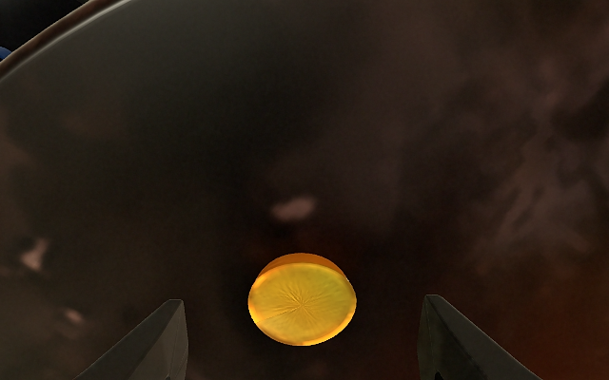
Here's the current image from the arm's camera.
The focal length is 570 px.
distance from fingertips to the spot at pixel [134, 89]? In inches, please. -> 2.2 inches
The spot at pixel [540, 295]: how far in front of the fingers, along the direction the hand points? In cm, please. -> 1.6 centimetres
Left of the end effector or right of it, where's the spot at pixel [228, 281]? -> Left
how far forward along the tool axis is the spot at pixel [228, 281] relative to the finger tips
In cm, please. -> 1.6 centimetres
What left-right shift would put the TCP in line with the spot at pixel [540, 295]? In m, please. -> Right: 0.055 metres
